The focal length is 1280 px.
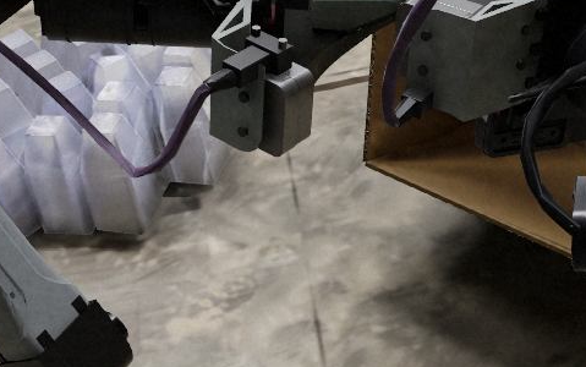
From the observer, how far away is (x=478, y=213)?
1030 mm

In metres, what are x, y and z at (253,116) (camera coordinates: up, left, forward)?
(0.032, 0.019, 0.624)

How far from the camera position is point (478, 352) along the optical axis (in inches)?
42.95

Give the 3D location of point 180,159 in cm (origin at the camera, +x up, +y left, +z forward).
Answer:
(2.5, 11.5, 131.4)

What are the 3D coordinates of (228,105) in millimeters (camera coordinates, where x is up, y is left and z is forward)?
(38, 32, 633)

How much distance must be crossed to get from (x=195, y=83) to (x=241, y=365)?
1.002 feet

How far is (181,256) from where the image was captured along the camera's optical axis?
1.249 meters

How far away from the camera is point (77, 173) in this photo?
126.1 cm

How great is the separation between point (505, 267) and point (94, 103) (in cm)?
44.9

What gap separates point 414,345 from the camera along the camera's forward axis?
1110 mm

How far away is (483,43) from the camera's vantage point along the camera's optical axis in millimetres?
625

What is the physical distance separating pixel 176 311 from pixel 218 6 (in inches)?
22.81

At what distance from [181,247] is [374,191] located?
7.80 inches

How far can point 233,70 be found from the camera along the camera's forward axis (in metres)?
0.600

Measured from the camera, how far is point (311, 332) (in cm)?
114.3

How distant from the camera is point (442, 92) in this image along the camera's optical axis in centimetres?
64.4
